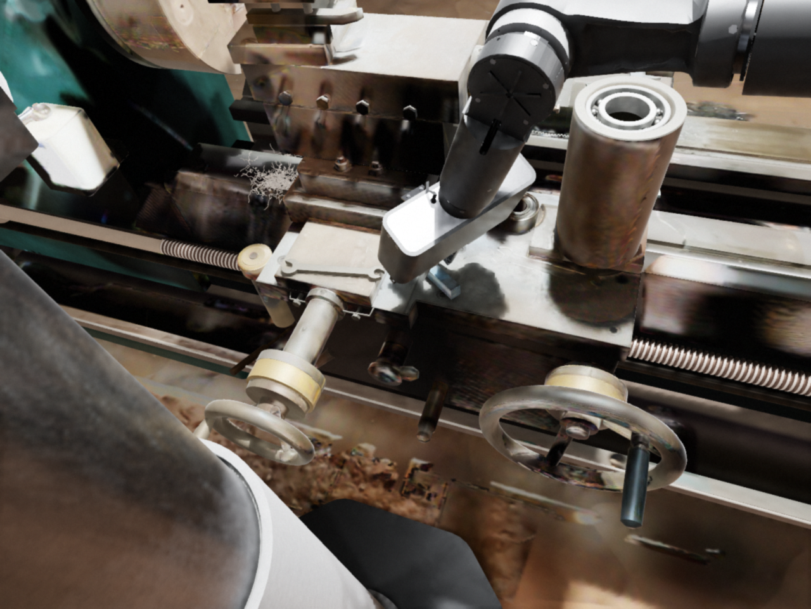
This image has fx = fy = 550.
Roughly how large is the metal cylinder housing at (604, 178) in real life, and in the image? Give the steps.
Real size ≈ 18.8 cm
Edge pixels: (574, 262), (641, 77)
Size in the image = √((641 - 574)² + (262 - 77)²) = 197 px
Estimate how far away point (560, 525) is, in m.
1.127
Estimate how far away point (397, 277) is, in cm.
50.4
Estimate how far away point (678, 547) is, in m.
1.080
